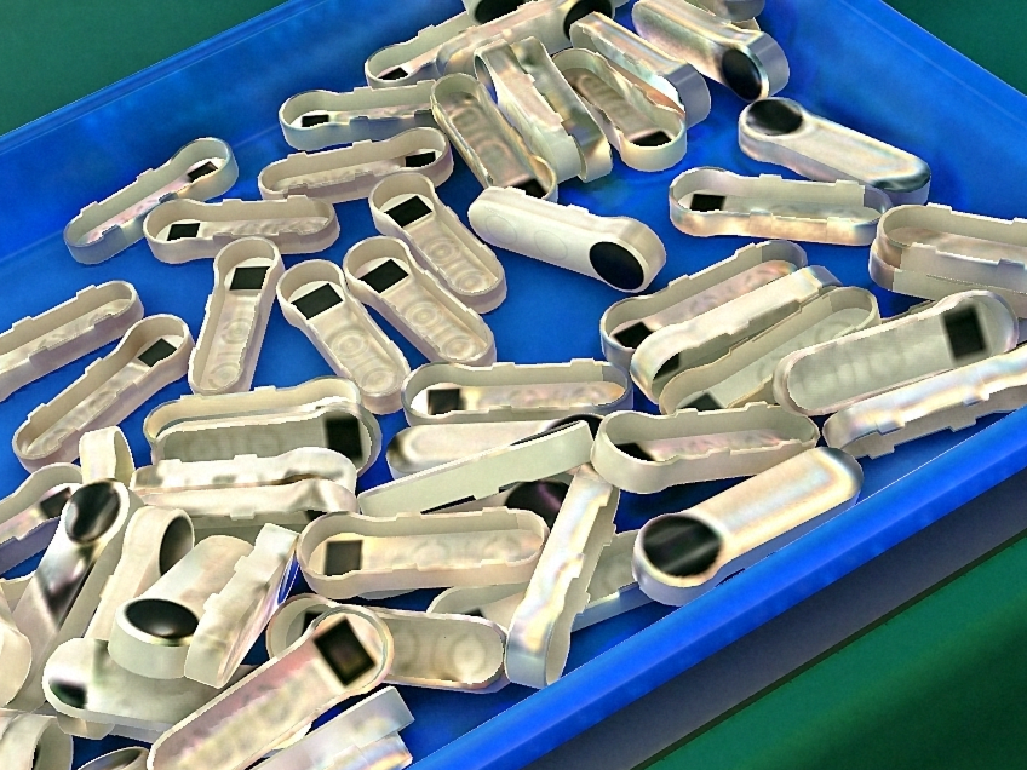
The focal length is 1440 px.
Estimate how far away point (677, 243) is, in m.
0.373
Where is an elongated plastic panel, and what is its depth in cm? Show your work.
Position in the image: (112, 223)
Endpoints: (68, 246), (232, 153)
Apparent size = sqrt((232 - 68)^2 + (246 - 153)^2) = 189 px
Actual size ≈ 5.6 cm
Distance = focal length * actual size / apparent size = 1440 * 5.6 / 189 = 42.7 cm
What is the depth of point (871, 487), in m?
0.316
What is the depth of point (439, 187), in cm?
40.3
